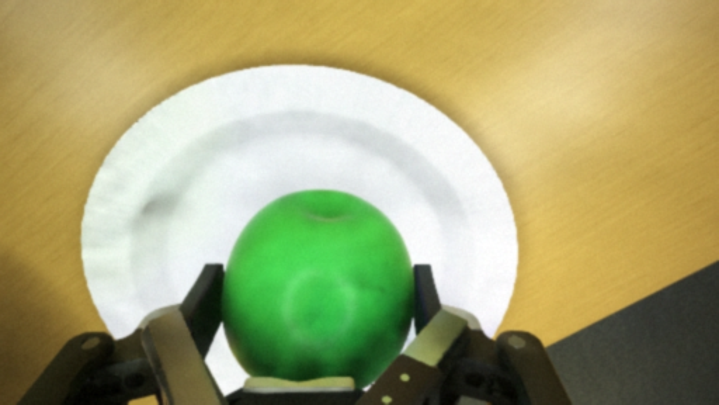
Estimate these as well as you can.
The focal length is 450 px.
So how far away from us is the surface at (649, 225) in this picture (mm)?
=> 254 mm
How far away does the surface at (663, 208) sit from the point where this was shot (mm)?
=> 249 mm
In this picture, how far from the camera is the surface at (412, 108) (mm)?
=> 204 mm
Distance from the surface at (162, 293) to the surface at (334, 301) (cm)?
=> 15.3 cm
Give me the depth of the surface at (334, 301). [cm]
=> 14.5 cm
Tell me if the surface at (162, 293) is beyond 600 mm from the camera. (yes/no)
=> No
